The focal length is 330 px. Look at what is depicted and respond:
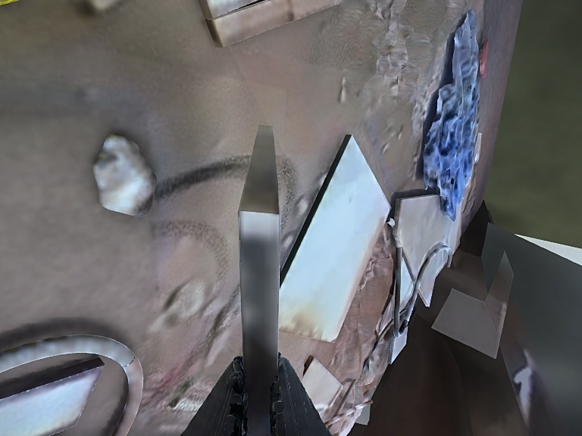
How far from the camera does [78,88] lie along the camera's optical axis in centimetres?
16.0

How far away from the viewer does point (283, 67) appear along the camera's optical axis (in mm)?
267

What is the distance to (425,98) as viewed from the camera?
21.49 inches

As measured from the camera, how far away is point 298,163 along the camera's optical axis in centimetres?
31.2

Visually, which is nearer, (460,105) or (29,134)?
(29,134)

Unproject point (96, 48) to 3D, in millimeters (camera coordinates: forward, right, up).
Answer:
(162, -94, 82)

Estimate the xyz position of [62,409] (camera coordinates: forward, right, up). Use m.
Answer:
(0.181, -0.123, -0.104)

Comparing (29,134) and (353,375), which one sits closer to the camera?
(29,134)

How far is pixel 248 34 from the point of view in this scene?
0.725 feet

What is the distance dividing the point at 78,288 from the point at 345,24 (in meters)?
0.30

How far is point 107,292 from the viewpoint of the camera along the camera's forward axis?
195 millimetres

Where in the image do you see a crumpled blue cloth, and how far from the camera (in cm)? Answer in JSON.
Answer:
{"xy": [442, 172], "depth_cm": 63.8}

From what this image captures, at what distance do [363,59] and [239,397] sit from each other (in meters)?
0.36

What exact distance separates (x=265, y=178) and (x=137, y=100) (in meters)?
0.14

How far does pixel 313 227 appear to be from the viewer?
0.34m

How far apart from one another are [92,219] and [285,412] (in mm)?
161

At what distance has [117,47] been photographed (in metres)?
0.17

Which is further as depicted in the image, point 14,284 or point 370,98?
point 370,98
